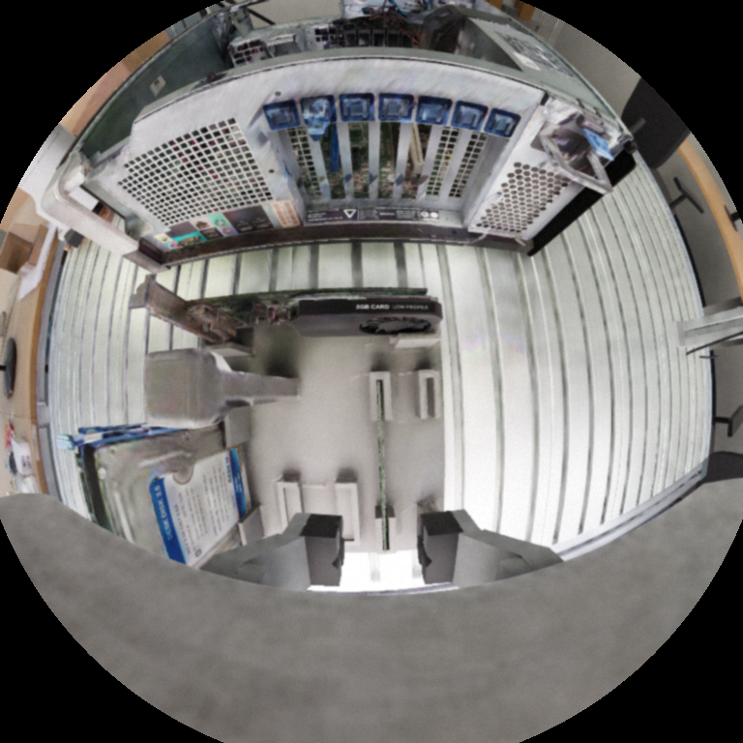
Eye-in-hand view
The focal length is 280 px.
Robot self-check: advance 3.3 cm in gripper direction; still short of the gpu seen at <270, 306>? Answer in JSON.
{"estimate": true}
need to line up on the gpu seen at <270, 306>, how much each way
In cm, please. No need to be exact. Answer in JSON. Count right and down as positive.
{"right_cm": -6, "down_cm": -10}
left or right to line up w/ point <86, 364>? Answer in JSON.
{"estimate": "left"}
